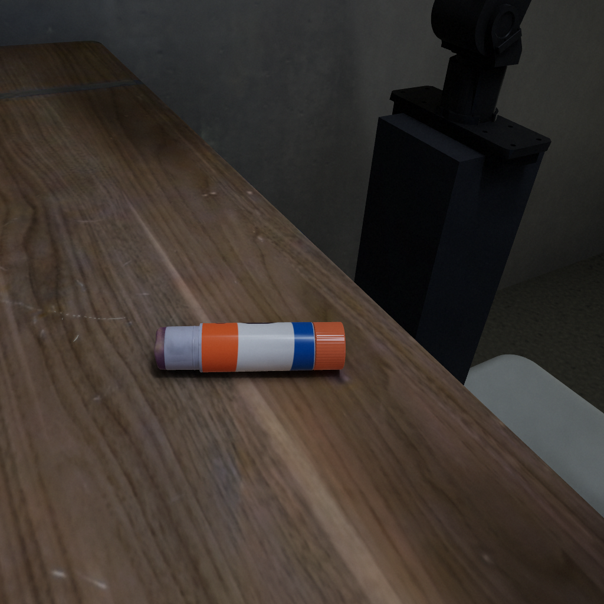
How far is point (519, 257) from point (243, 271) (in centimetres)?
163.3

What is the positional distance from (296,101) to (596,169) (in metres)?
1.173

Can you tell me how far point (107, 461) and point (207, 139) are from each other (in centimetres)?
87.0

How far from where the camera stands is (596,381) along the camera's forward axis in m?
1.568

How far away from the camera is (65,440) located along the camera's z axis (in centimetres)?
27.6

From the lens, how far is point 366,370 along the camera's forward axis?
32.8cm

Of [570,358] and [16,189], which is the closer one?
[16,189]

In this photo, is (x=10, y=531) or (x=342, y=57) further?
(x=342, y=57)

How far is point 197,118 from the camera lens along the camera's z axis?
3.323 ft

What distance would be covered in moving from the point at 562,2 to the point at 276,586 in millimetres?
1491

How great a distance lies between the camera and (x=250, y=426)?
290mm

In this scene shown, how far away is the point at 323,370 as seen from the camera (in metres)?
0.326

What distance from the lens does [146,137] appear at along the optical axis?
0.578 meters

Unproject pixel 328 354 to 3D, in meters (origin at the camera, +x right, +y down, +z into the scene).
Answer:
(0.014, 0.029, 0.309)

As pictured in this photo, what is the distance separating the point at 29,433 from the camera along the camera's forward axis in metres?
0.278

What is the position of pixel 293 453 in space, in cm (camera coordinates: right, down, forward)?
(-0.4, 7.6, 27.9)

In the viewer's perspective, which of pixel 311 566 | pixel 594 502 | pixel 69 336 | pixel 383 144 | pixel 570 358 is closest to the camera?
pixel 311 566

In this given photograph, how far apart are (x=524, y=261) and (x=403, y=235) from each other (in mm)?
1327

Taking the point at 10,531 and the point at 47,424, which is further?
the point at 47,424

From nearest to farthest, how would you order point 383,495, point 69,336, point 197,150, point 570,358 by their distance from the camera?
point 383,495 → point 69,336 → point 197,150 → point 570,358

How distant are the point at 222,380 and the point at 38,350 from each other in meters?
0.110

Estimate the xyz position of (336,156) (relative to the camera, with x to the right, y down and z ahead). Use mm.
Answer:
(76, -318, 1223)

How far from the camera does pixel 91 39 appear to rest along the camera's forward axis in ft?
2.810
